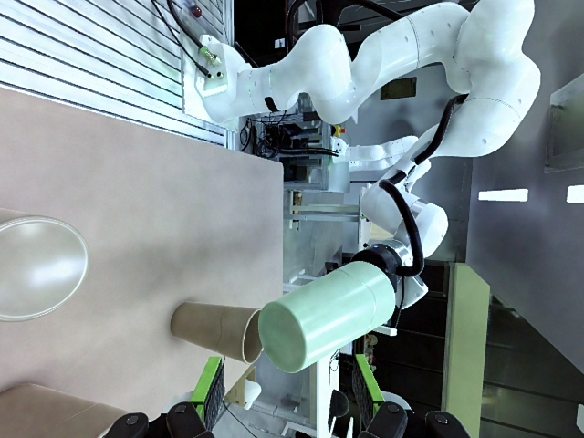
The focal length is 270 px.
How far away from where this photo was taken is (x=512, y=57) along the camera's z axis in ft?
1.65

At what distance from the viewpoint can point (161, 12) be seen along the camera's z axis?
1.987ft

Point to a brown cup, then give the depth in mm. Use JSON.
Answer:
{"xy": [196, 323], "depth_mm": 462}

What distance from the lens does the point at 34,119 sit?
292 millimetres

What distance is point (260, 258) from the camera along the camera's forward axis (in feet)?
2.66

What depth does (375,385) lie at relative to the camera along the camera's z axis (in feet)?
0.45

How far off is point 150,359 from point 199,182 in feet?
1.08

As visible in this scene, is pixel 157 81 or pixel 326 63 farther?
pixel 157 81

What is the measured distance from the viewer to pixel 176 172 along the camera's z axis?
486 mm

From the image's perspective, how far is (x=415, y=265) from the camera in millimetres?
427

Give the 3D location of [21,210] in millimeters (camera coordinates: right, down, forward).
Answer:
(-290, -9, 285)

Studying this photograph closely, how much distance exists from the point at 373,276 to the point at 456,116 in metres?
0.42

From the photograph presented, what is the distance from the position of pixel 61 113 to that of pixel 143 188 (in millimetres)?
138

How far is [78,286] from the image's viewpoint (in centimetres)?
19.2

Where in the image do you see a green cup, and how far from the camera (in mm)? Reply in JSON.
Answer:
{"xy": [288, 345], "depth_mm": 248}

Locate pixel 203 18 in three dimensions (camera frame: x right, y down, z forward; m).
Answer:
(-0.243, -0.550, 0.735)

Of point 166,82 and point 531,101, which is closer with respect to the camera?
point 531,101

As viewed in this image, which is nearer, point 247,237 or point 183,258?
point 183,258

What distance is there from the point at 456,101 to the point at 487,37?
0.11 meters
